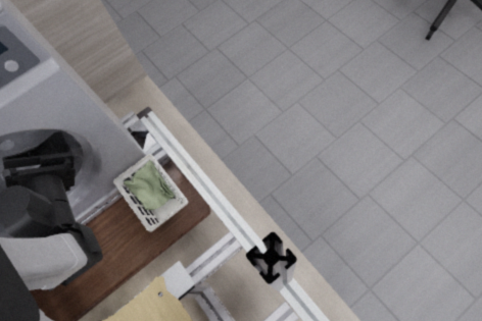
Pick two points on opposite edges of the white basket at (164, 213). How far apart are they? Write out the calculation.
Physical size ≈ 10.2 cm
Edge pixels: (130, 207), (170, 177)
Size in pixels = √((170 − 130)² + (207 − 177)²) = 50 px
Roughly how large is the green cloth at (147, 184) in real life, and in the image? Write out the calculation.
Physical size ≈ 9.3 cm
Edge pixels: (136, 171), (164, 204)
Size in pixels = √((164 − 136)² + (204 − 171)²) = 43 px
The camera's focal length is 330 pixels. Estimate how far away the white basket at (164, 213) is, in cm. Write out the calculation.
Depth = focal length × physical size / size in pixels = 330 × 10.2 / 50 = 67.3 cm
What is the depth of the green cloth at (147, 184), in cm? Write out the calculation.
Depth = focal length × physical size / size in pixels = 330 × 9.3 / 43 = 71.4 cm
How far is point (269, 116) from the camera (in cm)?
178.8
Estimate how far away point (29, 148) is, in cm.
66.7
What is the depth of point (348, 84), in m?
1.818
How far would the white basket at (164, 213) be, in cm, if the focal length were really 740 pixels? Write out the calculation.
Depth = focal length × physical size / size in pixels = 740 × 10.2 / 50 = 151.0 cm
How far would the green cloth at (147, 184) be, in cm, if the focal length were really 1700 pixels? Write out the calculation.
Depth = focal length × physical size / size in pixels = 1700 × 9.3 / 43 = 367.7 cm
